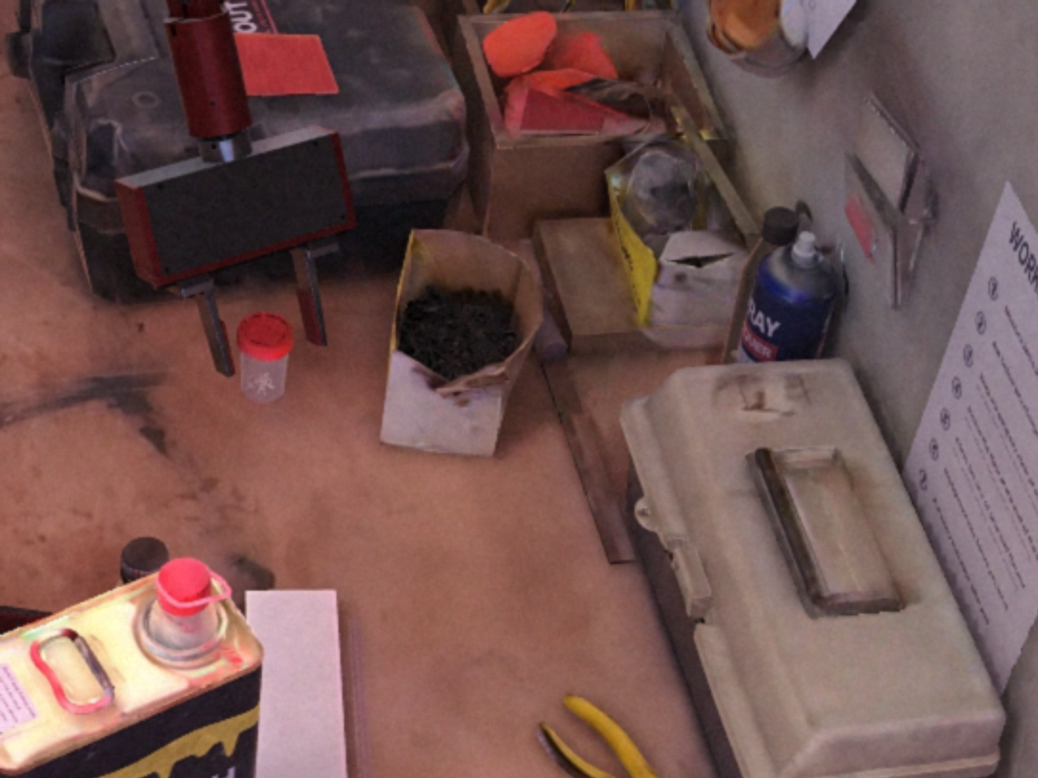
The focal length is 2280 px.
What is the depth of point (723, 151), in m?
1.99
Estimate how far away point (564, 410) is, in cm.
185.5
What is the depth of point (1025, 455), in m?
1.49
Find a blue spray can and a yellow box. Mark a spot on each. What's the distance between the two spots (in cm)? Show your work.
Blue spray can: pixel (784, 297), depth ≈ 174.6 cm
Yellow box: pixel (698, 226), depth ≈ 201.5 cm
Gap in the image plane ≈ 10.3 cm
Depth gap = 201.5 − 174.6 = 26.9 cm
Straight-line distance = √(gap in the image plane² + depth gap²) = √(10.3² + 26.9²) = 28.8 cm
